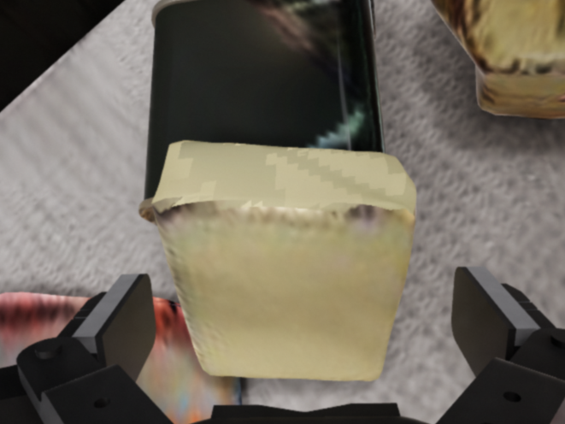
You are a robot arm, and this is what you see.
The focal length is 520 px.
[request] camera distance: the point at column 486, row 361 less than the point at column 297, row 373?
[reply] Yes
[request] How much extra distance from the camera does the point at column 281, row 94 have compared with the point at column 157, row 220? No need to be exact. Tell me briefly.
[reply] Close to 4 cm.
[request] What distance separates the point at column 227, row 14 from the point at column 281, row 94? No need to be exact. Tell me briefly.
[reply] Straight line: 4 cm.
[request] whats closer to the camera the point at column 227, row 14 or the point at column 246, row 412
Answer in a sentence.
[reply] The point at column 246, row 412 is nearer the lens.
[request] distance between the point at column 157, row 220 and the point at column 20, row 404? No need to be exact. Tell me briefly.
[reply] Around 6 cm, point to point.
